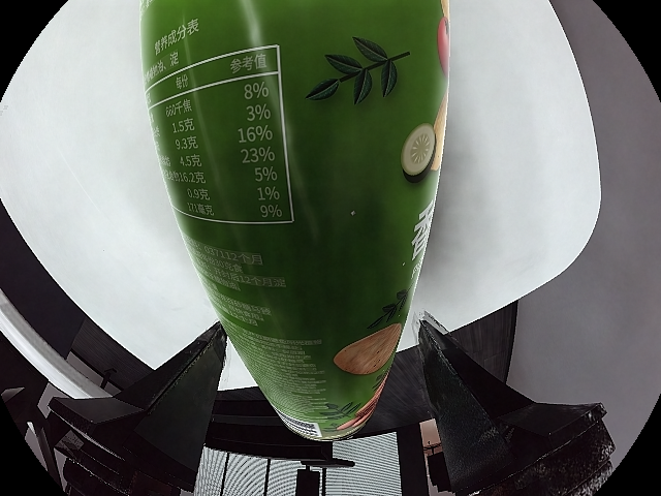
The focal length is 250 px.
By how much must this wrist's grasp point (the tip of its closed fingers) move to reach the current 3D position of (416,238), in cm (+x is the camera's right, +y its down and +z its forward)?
(2.1, -4.0, -6.0)

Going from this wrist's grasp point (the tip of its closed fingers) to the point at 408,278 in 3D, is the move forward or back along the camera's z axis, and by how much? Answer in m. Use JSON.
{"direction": "back", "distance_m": 0.054}

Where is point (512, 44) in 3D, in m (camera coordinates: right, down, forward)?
(0.076, -0.084, 0.058)

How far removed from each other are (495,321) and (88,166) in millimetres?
1654

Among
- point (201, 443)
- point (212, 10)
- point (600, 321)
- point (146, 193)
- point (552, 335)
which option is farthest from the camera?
point (552, 335)

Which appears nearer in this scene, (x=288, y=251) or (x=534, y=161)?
(x=288, y=251)

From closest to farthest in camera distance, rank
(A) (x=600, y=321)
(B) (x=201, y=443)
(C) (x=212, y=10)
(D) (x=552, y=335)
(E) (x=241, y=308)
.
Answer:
(C) (x=212, y=10) < (E) (x=241, y=308) < (B) (x=201, y=443) < (A) (x=600, y=321) < (D) (x=552, y=335)

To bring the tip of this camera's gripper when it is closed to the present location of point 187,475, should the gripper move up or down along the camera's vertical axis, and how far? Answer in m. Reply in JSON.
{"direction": "down", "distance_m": 0.048}

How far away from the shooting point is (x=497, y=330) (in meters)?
1.260

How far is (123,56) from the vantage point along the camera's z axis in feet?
0.197

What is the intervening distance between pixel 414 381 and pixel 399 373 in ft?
0.779

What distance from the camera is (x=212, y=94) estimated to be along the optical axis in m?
0.023

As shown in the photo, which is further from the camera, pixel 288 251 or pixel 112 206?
pixel 112 206

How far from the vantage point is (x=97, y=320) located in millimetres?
182

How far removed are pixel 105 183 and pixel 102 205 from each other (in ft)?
0.056

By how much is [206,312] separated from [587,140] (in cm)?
26.0

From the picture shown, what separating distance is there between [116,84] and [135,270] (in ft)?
0.385

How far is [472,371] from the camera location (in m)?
0.067

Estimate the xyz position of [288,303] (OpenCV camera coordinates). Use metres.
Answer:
(-0.007, 0.009, 0.041)

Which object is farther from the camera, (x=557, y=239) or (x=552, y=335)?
(x=552, y=335)

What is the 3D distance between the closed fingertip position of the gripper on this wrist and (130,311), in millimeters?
178

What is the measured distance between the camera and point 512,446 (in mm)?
36

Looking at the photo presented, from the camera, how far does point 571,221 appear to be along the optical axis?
0.339 ft

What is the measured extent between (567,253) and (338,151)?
0.616 feet

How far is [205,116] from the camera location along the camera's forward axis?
0.080ft

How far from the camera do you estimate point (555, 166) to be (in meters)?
0.087

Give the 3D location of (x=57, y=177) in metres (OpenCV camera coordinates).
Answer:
(-0.186, -0.048, 0.090)
